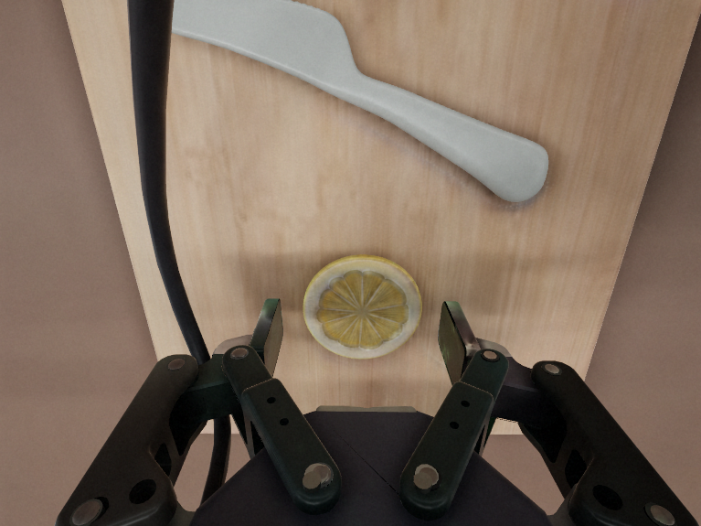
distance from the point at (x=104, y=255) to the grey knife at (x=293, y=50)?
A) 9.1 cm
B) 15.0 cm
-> B)
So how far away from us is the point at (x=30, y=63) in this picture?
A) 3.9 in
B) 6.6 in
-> B)
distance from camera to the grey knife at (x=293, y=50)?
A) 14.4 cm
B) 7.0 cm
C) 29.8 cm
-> A)
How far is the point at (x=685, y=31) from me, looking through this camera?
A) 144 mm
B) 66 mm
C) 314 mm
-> A)
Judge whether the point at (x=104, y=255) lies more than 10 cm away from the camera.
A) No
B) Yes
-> B)
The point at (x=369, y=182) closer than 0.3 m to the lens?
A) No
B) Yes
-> B)
